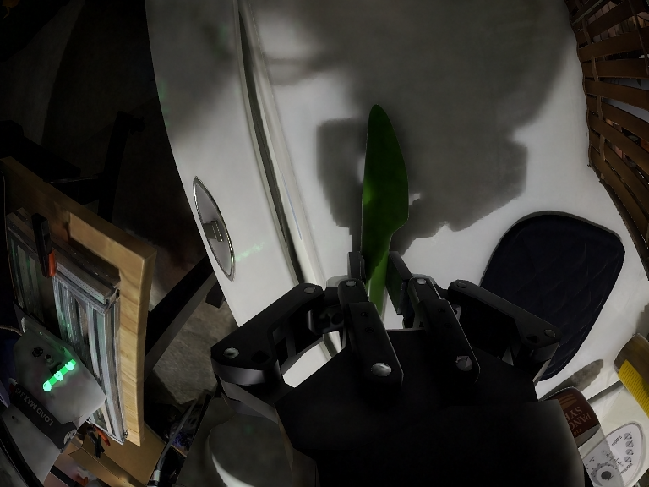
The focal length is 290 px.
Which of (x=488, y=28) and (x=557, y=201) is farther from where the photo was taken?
(x=557, y=201)

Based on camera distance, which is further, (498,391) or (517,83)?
(517,83)

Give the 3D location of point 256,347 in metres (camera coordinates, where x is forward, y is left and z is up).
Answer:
(0.085, 0.022, -0.033)

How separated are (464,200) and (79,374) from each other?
55.1 centimetres

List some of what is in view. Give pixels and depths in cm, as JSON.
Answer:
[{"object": "green plastic utensil", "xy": [384, 154], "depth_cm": 14.0}]

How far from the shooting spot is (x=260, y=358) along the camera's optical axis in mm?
84

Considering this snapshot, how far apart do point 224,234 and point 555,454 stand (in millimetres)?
246

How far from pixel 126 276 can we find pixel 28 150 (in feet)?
1.389

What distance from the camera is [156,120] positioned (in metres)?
0.984

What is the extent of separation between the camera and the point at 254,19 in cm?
13.8

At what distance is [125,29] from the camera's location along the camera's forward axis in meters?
0.816

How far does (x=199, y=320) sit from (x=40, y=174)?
1.157m

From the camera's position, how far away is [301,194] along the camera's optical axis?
0.178 metres

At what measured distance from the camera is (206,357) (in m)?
1.427

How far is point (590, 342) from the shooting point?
20.4 cm

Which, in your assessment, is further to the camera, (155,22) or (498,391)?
(155,22)

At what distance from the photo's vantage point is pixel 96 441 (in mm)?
419

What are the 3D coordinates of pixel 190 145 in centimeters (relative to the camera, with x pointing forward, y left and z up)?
(21.1, 11.2, 8.2)
